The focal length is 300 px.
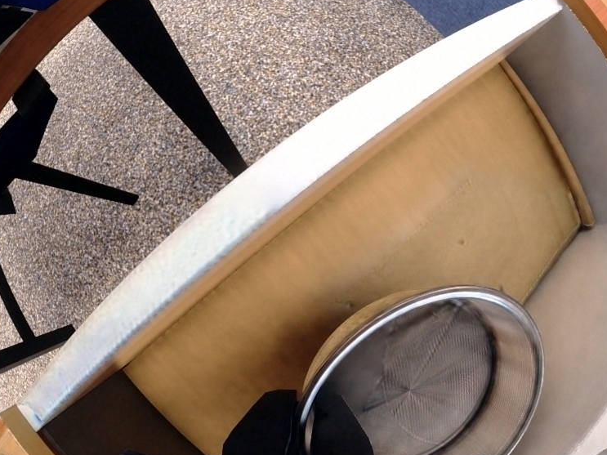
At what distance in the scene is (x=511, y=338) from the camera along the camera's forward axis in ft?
0.294

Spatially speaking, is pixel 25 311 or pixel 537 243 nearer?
pixel 537 243

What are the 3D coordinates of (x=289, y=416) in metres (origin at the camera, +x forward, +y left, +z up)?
(0.069, 0.004, -0.051)

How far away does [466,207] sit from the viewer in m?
0.156

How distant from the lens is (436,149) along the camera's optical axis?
15.4 centimetres

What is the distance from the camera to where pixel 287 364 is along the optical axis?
148 mm

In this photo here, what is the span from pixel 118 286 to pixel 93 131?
74.8 centimetres

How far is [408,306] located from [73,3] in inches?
6.93

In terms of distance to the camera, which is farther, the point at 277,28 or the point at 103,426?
the point at 277,28

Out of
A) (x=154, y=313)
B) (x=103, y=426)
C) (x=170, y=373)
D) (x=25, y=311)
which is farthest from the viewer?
(x=25, y=311)

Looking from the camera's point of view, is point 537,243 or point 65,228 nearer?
point 537,243

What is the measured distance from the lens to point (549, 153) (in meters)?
0.160

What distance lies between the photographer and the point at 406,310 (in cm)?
7.5

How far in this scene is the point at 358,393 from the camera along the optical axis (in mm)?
101

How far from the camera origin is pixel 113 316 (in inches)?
2.70

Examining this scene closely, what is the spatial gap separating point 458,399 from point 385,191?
0.361ft

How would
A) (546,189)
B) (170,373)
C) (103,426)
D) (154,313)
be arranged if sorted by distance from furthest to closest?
(546,189) → (170,373) → (103,426) → (154,313)

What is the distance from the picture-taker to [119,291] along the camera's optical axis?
2.71 inches

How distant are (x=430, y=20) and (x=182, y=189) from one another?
73.0 cm

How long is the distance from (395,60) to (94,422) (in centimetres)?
78.7

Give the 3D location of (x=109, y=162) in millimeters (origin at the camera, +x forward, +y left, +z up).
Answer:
(585, 456, 156)

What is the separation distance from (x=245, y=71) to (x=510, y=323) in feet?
2.234

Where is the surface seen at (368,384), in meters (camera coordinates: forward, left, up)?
(0.102, -0.025, -0.061)
